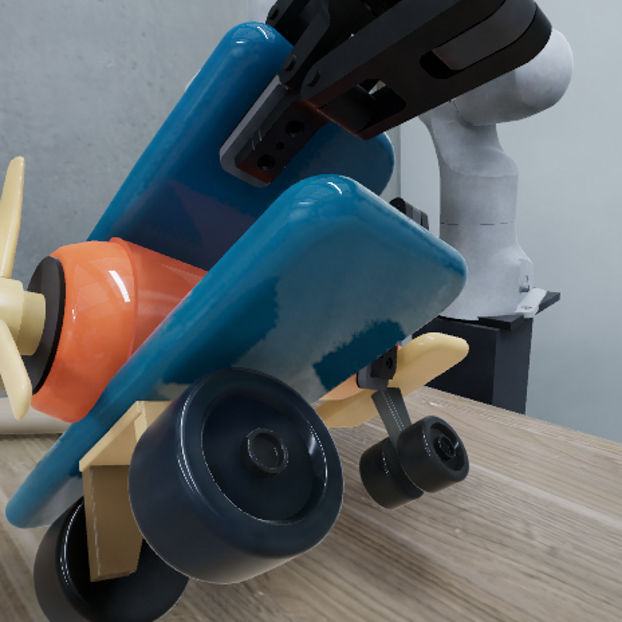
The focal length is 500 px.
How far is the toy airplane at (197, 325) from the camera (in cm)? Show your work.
Actual size ~ 12.2 cm
Opposite edges: (13, 414), (415, 221)
Size in pixels = sqrt((415 - 13)**2 + (414 - 221)**2) = 446 px
Distance = focal length * actual size / size in pixels = 500 * 12.2 / 446 = 13.7 cm
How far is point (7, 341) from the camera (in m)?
0.152
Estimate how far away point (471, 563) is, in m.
0.306
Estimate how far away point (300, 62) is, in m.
0.149
